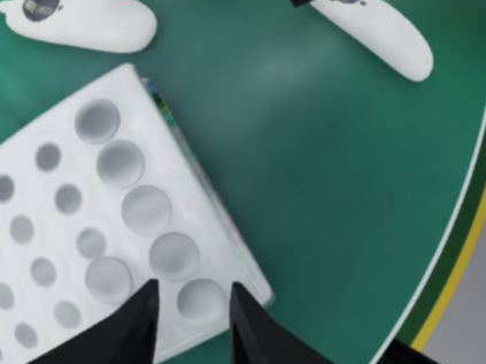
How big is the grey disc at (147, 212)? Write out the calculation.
Physical size: about 2.0 cm
Edge pixels: (147, 184), (147, 236)
Size in the image = 236 - 184 = 52 px
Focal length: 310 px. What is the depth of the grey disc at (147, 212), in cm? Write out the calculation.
Depth = focal length * physical size / size in the image = 310 * 2.0 / 52 = 11.9 cm
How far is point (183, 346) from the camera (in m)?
0.13
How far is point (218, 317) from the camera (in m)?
0.12
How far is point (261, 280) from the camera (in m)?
0.13
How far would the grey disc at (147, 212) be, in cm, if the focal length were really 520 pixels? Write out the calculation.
Depth = focal length * physical size / size in the image = 520 * 2.0 / 52 = 20.0 cm
